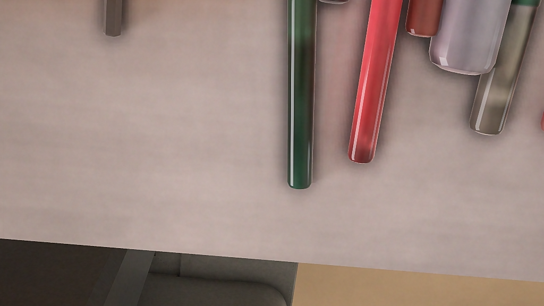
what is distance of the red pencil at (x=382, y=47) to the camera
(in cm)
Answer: 11 cm.
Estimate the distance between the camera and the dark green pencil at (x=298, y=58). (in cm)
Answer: 11 cm.
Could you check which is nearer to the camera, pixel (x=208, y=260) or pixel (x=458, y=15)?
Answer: Pixel (x=458, y=15).
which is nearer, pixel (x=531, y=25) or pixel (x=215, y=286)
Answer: Pixel (x=531, y=25).
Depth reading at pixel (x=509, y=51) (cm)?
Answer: 11 cm.
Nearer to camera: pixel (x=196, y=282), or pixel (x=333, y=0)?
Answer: Pixel (x=333, y=0).
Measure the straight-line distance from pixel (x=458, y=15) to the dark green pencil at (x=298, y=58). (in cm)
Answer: 3 cm.
